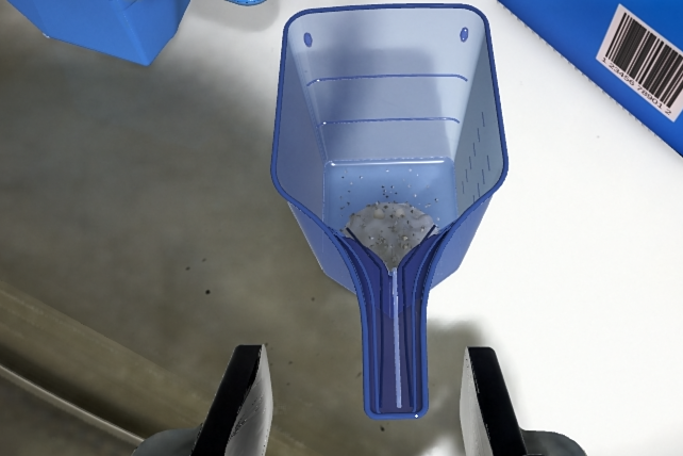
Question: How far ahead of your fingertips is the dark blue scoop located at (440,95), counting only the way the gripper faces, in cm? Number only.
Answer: 10.4

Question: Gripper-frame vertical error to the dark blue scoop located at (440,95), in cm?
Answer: 4.5 up

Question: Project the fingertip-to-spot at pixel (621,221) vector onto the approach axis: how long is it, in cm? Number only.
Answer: 9.7

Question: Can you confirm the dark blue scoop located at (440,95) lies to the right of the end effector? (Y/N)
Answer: Y

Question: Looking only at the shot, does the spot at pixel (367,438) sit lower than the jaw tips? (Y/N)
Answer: Y

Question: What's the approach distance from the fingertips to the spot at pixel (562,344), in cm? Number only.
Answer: 5.9

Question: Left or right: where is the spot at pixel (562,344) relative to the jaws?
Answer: right

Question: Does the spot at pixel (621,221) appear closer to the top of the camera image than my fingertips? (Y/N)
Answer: Y

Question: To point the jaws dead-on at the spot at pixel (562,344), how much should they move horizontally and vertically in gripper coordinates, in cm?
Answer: 6.9 right, then 3.4 down

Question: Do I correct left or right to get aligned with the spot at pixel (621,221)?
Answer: right

